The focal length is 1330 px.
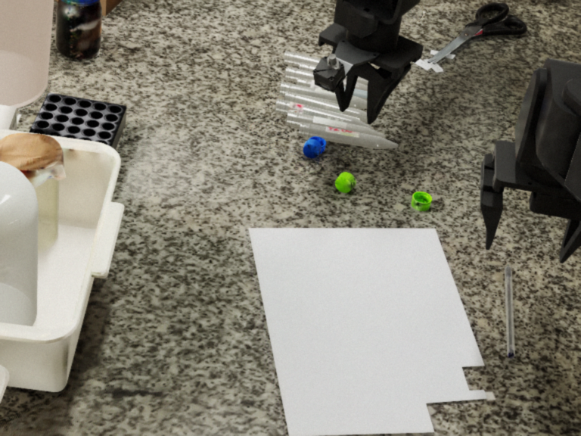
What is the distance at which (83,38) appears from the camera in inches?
63.57

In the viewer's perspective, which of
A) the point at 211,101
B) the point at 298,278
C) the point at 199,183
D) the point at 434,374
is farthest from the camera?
the point at 211,101

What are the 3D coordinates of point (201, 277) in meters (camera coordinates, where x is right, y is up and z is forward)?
(-0.091, -0.061, 1.353)

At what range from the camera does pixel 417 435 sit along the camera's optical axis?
1.222 m

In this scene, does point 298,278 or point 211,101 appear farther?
point 211,101

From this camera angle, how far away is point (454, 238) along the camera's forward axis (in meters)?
1.456

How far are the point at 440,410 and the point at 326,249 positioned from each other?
24.1 cm

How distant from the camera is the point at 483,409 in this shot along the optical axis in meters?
1.258

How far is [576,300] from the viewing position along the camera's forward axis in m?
1.400

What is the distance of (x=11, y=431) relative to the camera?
1.163 m

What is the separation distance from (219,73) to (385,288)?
0.423 meters

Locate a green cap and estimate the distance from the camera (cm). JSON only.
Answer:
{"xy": [346, 181], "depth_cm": 148.3}

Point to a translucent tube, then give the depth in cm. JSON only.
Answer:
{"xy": [307, 127], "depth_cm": 156.0}

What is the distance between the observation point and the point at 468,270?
141.7 cm

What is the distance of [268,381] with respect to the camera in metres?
1.251

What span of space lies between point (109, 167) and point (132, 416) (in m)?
0.278

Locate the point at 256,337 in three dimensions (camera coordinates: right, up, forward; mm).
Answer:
(-33, -116, 1295)

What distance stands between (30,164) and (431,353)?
432 millimetres

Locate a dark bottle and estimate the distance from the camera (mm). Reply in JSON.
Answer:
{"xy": [81, 20], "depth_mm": 1598}

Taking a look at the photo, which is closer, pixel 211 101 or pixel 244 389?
pixel 244 389

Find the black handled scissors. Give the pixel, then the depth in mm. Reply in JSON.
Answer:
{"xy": [497, 27], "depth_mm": 1813}
